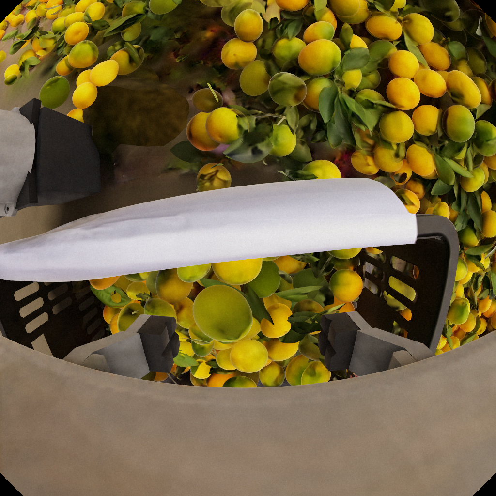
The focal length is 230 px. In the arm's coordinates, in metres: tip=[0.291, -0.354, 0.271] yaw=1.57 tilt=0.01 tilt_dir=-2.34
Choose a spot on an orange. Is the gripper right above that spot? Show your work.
Orange: pixel (246, 31)
Where the gripper would land: (249, 246)
Error right in the picture ≈ 0.001 m
Error up in the picture ≈ 0.298 m
Picture right, in the arm's axes = (cos(yaw), sin(yaw)) = (cos(1.57), sin(1.57)) = (0.001, 1.000)
Picture up, in the arm's axes = (-sin(yaw), cos(yaw)) = (-1.000, 0.001)
Move = error right × picture right + error up × picture up = 0.001 × (0.001, 1.000) + 0.298 × (-1.000, 0.001) = (-0.298, 0.001) m
Target = tip + move = (0.291, -0.354) + (-0.298, 0.001) = (-0.007, -0.353) m
Length of the move = √((-0.298)² + 0.001²) = 0.298 m
Lined up (within 0.02 m)? 0.298 ≥ 0.02, so no
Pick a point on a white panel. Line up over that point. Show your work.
White panel: pixel (166, 240)
Where the gripper would land: (249, 246)
Error right in the picture ≈ -0.048 m
Error up in the picture ≈ 0.031 m
Picture right, in the arm's axes = (cos(yaw), sin(yaw)) = (cos(1.57), sin(1.57)) = (0.001, 1.000)
Picture up, in the arm's axes = (-sin(yaw), cos(yaw)) = (-1.000, 0.001)
Move = error right × picture right + error up × picture up = -0.048 × (0.001, 1.000) + 0.031 × (-1.000, 0.001) = (-0.031, -0.048) m
Target = tip + move = (0.291, -0.354) + (-0.031, -0.048) = (0.260, -0.402) m
Length of the move = √((-0.031)² + (-0.048)²) = 0.057 m
Lined up before moving (within 0.02 m)? 0.057 ≥ 0.02, so no
